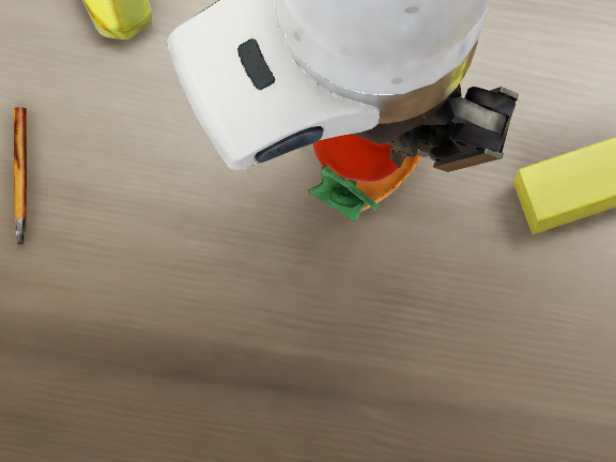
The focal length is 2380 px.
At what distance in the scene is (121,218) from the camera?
1230 mm

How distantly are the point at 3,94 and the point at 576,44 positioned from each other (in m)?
0.30

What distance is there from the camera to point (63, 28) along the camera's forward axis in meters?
1.25

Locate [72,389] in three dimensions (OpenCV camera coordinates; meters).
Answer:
(-0.120, 0.081, 1.209)

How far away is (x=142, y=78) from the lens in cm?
124.8

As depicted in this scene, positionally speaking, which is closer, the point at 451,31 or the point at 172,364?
the point at 451,31

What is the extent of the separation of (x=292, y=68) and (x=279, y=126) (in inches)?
0.96

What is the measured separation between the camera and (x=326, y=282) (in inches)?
48.16

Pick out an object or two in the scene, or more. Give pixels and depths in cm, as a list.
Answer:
- pencil (21,174): 122.8 cm
- yellow block (600,178): 120.7 cm

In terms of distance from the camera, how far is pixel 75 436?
1203mm

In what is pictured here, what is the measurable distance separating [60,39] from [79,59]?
0.01 meters

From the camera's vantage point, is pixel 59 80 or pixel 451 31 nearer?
pixel 451 31

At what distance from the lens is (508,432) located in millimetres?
1206

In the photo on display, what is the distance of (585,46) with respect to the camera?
125.5 centimetres

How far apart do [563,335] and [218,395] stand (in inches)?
7.03

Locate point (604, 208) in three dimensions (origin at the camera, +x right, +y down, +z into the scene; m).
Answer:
(0.153, -0.012, 1.225)

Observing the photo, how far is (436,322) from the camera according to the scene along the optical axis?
1.22 metres
